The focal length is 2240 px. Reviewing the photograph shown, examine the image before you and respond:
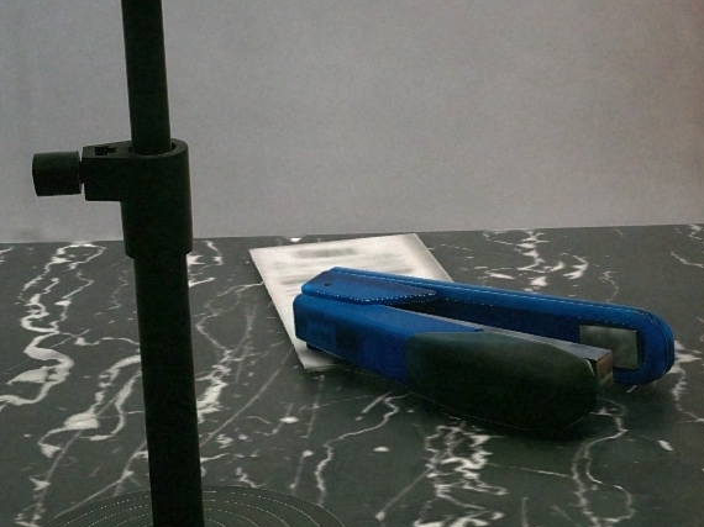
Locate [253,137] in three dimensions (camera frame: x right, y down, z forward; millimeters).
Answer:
(-49, -63, 1114)

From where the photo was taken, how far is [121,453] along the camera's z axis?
0.83 m

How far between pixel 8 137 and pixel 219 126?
10.6cm

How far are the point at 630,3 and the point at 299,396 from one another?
0.32 metres

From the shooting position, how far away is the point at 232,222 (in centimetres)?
112.8

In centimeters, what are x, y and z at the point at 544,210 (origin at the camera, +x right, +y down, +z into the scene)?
(9.6, -2.6, 111.9)

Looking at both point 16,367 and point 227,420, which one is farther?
point 16,367

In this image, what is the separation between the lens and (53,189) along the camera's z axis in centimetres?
64.1

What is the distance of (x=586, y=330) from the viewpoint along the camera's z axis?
0.87 m

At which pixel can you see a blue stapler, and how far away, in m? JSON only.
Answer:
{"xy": [547, 337], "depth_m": 0.882}

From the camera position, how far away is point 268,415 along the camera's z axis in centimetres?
85.7

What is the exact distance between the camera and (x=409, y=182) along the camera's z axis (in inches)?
43.99

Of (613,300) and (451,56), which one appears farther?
(451,56)

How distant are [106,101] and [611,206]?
10.09 inches

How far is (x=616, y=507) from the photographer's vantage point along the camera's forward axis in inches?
29.78

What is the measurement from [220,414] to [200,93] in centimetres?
28.6

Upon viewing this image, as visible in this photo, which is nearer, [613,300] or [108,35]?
[613,300]

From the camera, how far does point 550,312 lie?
0.87 meters
